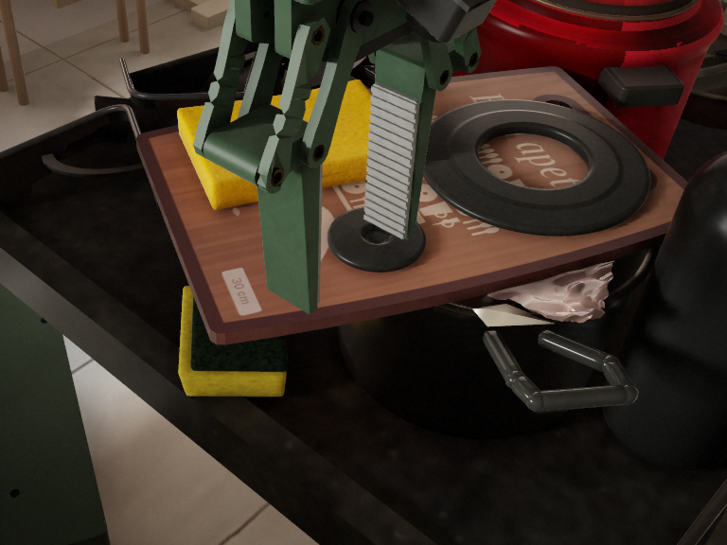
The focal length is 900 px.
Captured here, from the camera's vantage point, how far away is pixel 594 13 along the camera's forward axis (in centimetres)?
62.2

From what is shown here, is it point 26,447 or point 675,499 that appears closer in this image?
point 675,499

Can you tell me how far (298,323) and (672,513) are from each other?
0.824ft

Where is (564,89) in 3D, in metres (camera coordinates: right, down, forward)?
(0.138, -0.125, 0.617)

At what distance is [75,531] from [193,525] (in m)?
0.395

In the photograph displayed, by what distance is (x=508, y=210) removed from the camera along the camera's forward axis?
0.502m

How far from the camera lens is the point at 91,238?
25.42 inches

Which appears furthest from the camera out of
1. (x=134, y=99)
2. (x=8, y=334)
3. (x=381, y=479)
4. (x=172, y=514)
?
(x=172, y=514)

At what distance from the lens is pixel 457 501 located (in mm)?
510

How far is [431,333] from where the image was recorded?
48.3cm

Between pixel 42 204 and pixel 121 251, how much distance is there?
0.266 feet

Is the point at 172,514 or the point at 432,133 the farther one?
the point at 172,514

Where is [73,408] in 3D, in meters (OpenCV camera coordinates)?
(-0.406, 0.190, 1.264)

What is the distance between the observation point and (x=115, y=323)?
0.580 metres

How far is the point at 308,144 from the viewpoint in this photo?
0.966 feet

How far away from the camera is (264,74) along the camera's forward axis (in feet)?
0.999

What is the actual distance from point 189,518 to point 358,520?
43.16 inches
